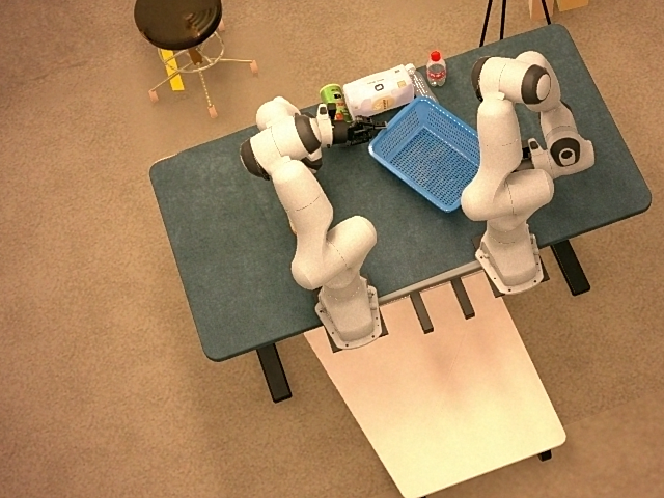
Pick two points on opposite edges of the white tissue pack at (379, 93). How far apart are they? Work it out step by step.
Real span ~ 12.4 cm
Opposite edges: (373, 74), (385, 110)
Span in pixels = sqrt((385 - 373)**2 + (110 - 74)**2) = 38 px
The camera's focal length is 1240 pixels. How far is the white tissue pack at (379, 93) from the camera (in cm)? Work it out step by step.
Depth = focal length * real span / span in pixels = 1240 * 12.4 / 38 = 404.6 cm
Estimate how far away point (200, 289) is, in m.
3.700
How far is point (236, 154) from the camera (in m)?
3.893
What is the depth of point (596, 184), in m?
3.774
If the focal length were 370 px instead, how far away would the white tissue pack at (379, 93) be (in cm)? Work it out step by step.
Depth = focal length * real span / span in pixels = 370 * 12.4 / 38 = 120.7 cm
